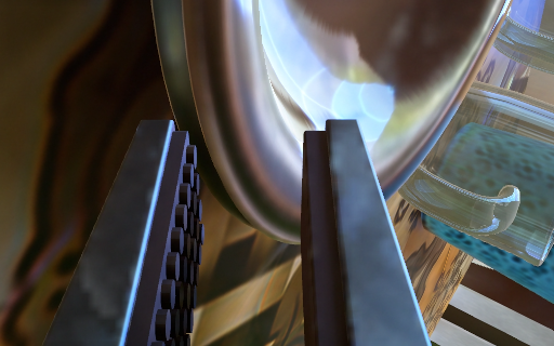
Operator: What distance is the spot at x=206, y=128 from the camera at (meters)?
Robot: about 0.121 m
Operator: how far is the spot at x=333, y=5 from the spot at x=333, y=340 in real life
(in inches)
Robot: about 6.4 in
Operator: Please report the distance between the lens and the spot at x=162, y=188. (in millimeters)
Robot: about 78 mm
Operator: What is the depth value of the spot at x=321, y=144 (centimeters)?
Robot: about 8.4 cm
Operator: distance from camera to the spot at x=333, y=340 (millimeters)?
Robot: about 60 mm
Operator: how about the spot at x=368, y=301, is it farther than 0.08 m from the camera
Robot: no
